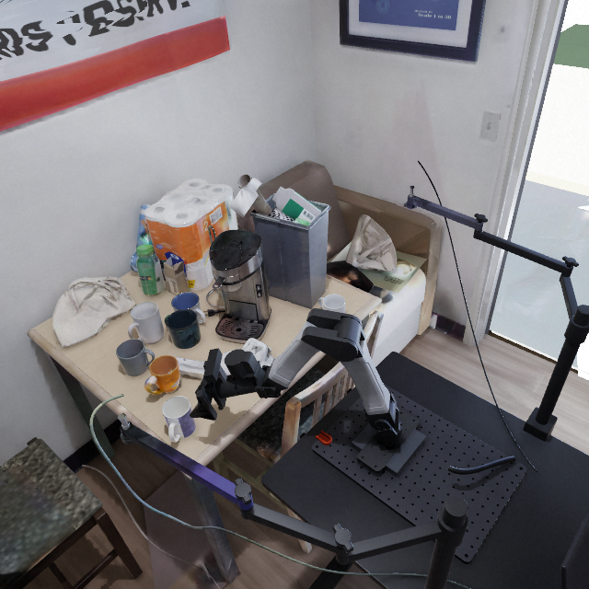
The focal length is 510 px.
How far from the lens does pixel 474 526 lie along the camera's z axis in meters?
1.166

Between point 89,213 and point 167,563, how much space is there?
1.331 m

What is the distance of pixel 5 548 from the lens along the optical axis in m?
1.518

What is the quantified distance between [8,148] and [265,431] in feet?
4.022

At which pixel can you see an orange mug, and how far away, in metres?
(163, 368), 1.577 metres

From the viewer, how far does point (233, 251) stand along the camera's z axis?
1568 mm

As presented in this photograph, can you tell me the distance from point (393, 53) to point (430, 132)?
362mm

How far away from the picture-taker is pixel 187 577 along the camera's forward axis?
187.0 cm

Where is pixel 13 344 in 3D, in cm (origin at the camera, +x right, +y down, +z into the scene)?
(-99.7, 17.8, 180.6)

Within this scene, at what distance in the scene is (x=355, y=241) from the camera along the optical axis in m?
2.447

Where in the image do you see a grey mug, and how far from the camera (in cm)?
(129, 353), 164.7 cm

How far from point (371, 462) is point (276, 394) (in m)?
0.297

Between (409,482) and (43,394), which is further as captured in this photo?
(43,394)

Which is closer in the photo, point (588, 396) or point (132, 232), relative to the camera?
point (132, 232)

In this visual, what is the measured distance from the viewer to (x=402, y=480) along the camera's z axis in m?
1.266

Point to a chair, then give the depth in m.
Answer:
(61, 519), 1.578 m

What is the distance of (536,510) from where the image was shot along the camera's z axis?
1.198 m

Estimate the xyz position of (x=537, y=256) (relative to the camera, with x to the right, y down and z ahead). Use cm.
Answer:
(62.2, -9.8, 130.6)

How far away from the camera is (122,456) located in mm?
2298

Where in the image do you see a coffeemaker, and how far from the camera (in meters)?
[237,246], 1.588 meters

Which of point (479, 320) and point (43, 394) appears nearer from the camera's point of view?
point (43, 394)

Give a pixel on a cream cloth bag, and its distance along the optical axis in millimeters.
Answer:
[95,296], 1811 millimeters
